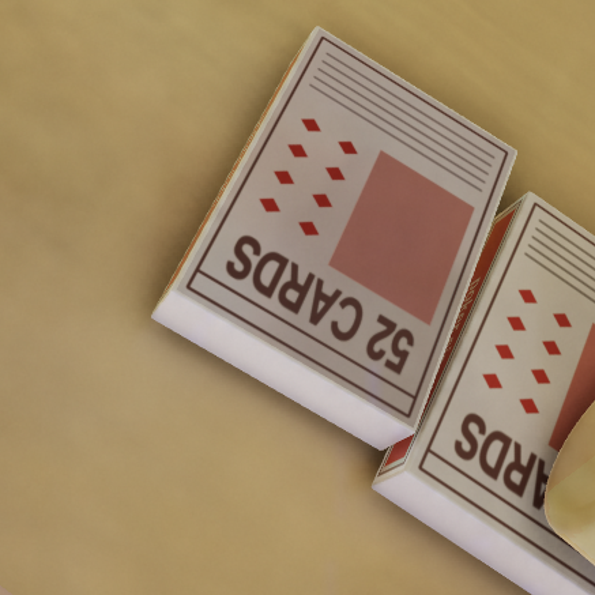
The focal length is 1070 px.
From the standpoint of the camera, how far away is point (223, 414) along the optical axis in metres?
0.253

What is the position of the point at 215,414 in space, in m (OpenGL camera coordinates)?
(-0.019, -0.027, -0.252)

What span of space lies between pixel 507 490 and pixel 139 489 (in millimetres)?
84

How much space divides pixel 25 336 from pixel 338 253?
7.6 centimetres

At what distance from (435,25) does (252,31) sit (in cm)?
6.2

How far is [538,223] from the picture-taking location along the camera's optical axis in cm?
28.6

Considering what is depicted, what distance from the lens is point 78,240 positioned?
0.834 feet

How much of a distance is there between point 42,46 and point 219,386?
0.098 metres

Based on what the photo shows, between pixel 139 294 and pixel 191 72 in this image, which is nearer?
pixel 139 294

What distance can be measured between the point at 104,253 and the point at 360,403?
0.070 meters

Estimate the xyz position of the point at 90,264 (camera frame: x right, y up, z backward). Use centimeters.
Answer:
(-4.9, 0.8, -25.3)

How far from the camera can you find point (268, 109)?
270 millimetres

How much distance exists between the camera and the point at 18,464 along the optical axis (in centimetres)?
23.1

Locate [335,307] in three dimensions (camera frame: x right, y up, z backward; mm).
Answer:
(9, -2, -253)

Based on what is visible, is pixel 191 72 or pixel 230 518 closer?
pixel 230 518

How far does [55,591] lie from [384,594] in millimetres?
76

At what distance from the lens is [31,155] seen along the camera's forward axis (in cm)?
25.7

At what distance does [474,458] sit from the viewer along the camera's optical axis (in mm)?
253

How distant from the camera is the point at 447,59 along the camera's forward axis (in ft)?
1.051

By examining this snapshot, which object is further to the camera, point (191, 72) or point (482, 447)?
point (191, 72)

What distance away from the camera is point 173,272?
0.261m
